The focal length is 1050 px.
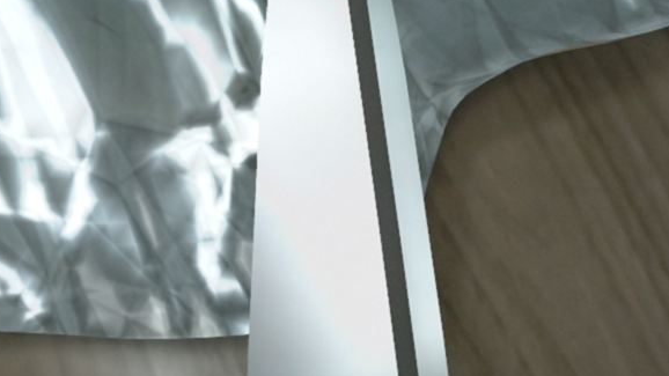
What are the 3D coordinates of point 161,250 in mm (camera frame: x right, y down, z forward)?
(-41, 15, 249)

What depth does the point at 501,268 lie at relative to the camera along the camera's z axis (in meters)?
0.261

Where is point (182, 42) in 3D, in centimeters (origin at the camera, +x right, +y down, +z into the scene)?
(-3.7, -3.5, 25.4)

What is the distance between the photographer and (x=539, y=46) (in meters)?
0.270

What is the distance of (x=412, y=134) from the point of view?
8.3 cm

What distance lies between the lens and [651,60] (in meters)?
0.274

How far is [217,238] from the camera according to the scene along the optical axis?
0.247m

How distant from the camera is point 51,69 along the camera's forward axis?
0.257 meters

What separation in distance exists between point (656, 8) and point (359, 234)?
21.6cm

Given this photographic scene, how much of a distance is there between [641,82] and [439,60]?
54mm

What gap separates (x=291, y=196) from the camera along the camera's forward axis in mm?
82

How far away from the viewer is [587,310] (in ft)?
0.848

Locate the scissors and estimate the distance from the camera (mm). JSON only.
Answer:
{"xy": [337, 124], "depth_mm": 82}

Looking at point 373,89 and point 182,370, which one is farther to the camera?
point 182,370

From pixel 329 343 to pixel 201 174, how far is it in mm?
176

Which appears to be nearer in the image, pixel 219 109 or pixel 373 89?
pixel 373 89

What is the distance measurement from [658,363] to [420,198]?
19.2 cm

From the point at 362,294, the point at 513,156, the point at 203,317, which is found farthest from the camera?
the point at 513,156
